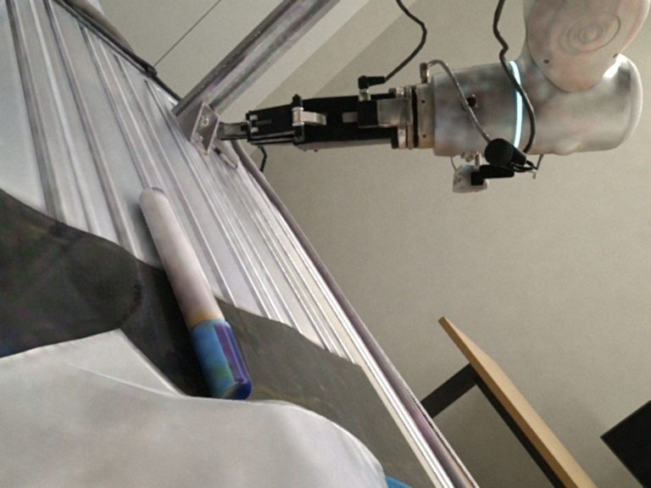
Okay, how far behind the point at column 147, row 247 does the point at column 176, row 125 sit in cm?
The point at column 176, row 125 is 26.4 centimeters farther back.
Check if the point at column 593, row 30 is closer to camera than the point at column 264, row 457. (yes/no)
no
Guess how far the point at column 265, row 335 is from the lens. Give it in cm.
About 33.5 centimeters.
